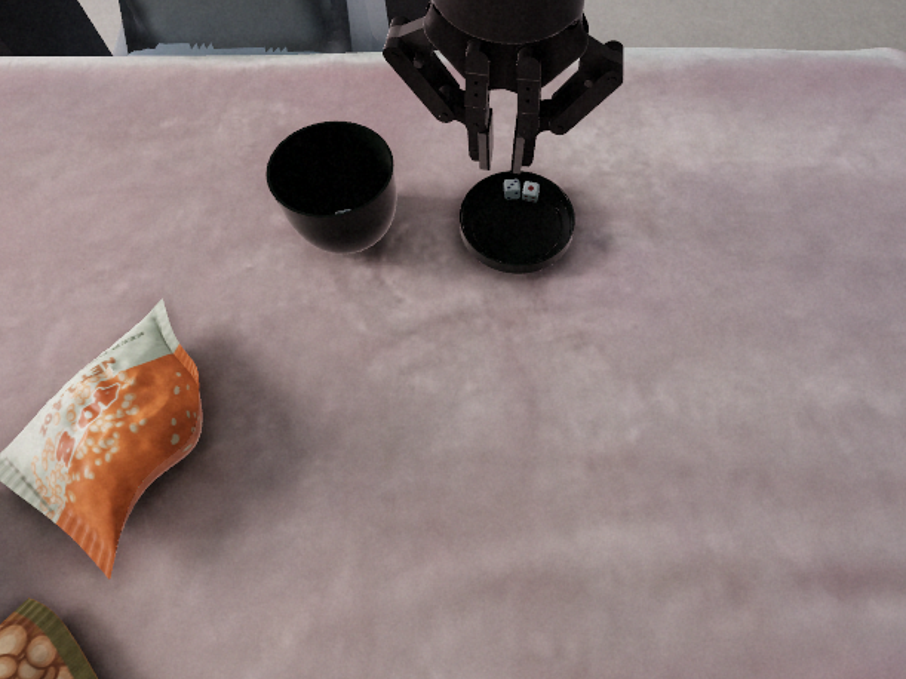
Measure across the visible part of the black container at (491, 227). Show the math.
Physical size ≈ 8.3 cm
Edges: (460, 222), (575, 222)
Size in pixels = 575 - 460 = 115 px
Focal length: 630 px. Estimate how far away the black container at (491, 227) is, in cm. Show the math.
Depth = focal length × physical size / size in pixels = 630 × 8.3 / 115 = 45.5 cm
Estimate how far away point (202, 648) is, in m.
0.32
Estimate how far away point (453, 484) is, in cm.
36.8
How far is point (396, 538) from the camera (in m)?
0.35
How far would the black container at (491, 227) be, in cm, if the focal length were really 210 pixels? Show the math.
Depth = focal length × physical size / size in pixels = 210 × 8.3 / 115 = 15.2 cm
